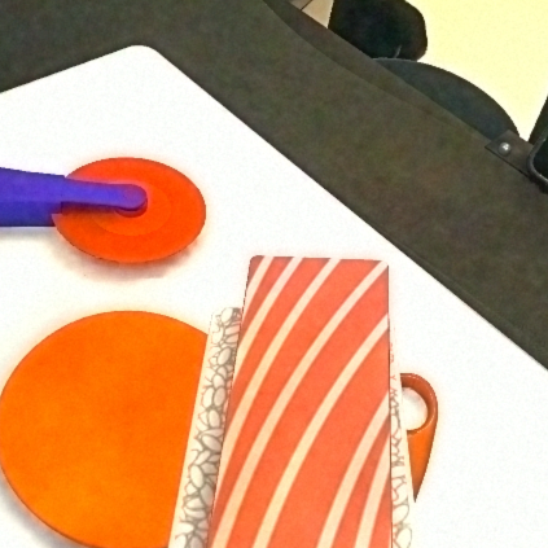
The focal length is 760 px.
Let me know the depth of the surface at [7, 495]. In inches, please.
9.1 in

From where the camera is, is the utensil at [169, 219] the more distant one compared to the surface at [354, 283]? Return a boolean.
true

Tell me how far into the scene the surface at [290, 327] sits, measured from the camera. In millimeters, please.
124 mm

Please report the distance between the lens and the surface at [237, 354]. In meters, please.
0.120 m

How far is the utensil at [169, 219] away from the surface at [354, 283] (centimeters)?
18.2 cm

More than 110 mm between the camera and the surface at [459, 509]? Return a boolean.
true

